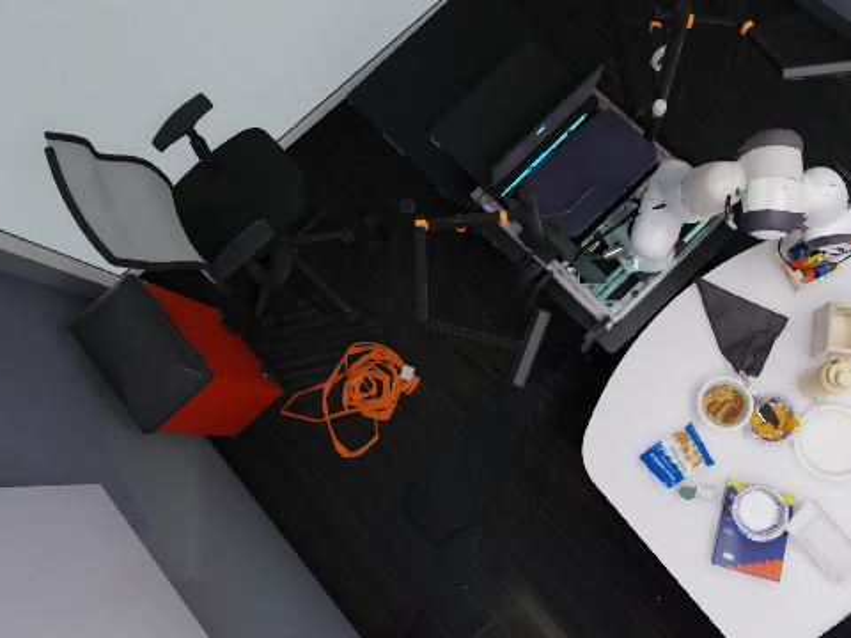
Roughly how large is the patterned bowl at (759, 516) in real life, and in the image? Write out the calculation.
Real size: about 14.9 cm
Opposite edges: (760, 484), (760, 540)
Size in the image = 540 - 484 = 56 px
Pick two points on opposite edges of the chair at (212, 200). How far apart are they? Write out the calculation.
Real size: about 61.1 cm
Opposite edges: (181, 276), (241, 131)
Size in the image = sqrt((241 - 181)^2 + (276 - 131)^2) = 157 px
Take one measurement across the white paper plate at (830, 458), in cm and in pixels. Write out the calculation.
Real size: about 22.1 cm
Opposite edges: (833, 402), (833, 481)
Size in the image = 481 - 402 = 79 px
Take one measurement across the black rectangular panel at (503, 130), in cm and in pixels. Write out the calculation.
Real size: about 42.4 cm
Opposite edges: (462, 170), (567, 70)
Size in the image = sqrt((567 - 462)^2 + (170 - 70)^2) = 145 px
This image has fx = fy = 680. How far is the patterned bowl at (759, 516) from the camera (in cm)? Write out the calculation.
Distance = focal length * real size / size in the image = 680 * 14.9 / 56 = 180.9 cm
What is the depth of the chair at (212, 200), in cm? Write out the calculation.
Distance = focal length * real size / size in the image = 680 * 61.1 / 157 = 264.6 cm
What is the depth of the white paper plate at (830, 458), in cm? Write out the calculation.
Distance = focal length * real size / size in the image = 680 * 22.1 / 79 = 190.2 cm
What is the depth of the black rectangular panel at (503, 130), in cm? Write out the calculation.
Distance = focal length * real size / size in the image = 680 * 42.4 / 145 = 198.8 cm
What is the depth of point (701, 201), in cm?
140.4
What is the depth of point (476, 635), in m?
2.65
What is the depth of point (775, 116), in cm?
293.1
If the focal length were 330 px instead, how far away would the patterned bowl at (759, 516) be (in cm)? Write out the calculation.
Distance = focal length * real size / size in the image = 330 * 14.9 / 56 = 87.8 cm
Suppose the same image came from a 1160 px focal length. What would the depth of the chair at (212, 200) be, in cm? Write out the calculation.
Distance = focal length * real size / size in the image = 1160 * 61.1 / 157 = 451.4 cm
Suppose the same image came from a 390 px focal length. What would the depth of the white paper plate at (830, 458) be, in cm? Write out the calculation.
Distance = focal length * real size / size in the image = 390 * 22.1 / 79 = 109.1 cm
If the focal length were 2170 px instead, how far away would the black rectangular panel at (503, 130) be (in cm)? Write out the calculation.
Distance = focal length * real size / size in the image = 2170 * 42.4 / 145 = 634.5 cm
